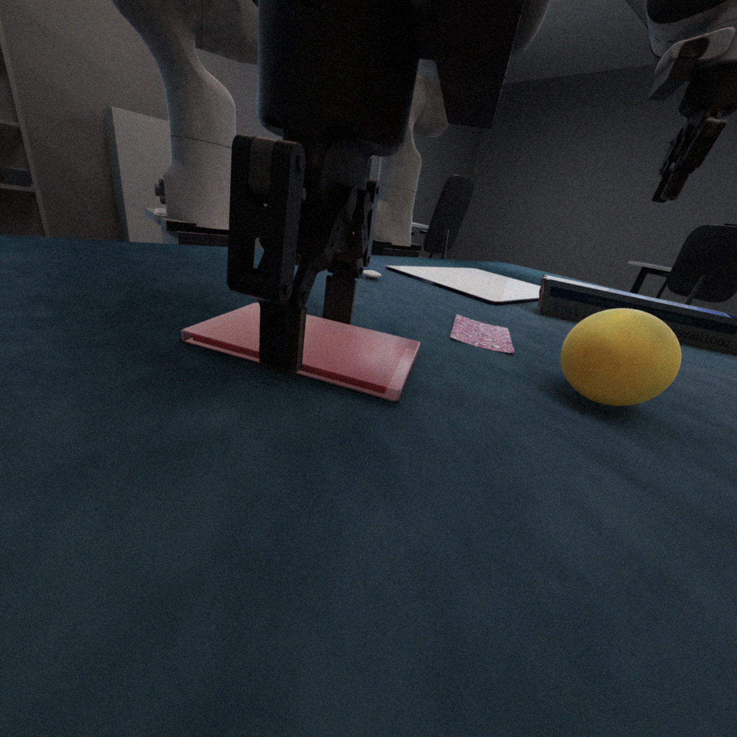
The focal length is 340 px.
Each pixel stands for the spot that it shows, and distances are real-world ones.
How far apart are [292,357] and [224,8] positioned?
678 millimetres

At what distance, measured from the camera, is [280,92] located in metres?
0.14

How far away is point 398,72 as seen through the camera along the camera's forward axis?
14.5cm

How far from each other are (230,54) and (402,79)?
65.3 cm

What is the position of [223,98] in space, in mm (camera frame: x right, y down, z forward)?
(-248, -463, 581)

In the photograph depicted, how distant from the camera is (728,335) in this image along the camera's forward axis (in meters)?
0.41

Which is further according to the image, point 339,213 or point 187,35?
point 187,35

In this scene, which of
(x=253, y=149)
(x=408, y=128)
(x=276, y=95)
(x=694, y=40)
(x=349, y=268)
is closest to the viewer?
(x=253, y=149)

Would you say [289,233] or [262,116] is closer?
[289,233]

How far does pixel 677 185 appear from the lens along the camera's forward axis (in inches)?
21.43

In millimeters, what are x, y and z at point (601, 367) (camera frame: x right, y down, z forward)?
(137, -1, 199)

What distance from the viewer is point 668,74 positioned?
50.2 cm

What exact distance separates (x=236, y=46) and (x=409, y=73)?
63.3 centimetres

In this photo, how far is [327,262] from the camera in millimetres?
168

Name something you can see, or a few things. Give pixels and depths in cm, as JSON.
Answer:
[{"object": "yellow ball", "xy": [603, 348], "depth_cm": 19.8}, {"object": "red card case", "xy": [334, 348], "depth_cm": 21.2}, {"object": "white board", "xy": [509, 293], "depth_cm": 53.4}, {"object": "pink card", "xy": [467, 327], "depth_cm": 33.6}]

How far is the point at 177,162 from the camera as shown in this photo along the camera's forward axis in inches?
23.72

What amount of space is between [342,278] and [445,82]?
131mm

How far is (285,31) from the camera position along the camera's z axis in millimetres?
134
